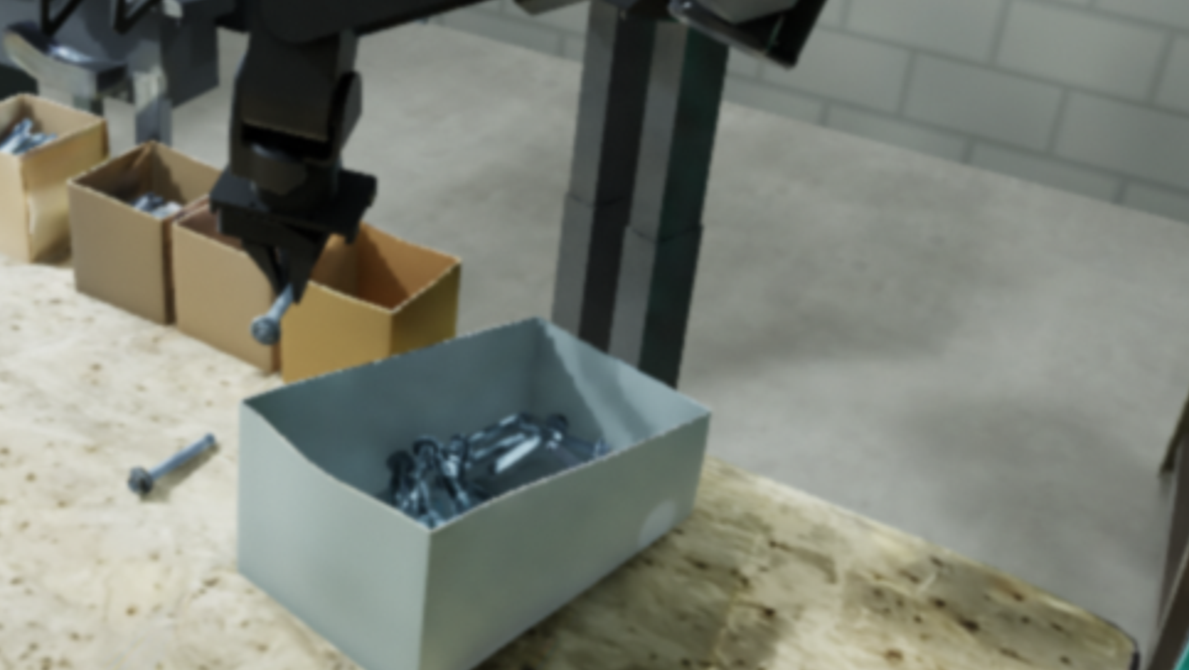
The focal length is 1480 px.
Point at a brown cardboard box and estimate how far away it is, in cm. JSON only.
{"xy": [126, 267], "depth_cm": 129.0}
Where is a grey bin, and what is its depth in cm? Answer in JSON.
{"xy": [476, 580], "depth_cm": 94.0}
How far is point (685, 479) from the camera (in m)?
1.113
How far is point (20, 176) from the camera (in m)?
1.319
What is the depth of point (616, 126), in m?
1.582
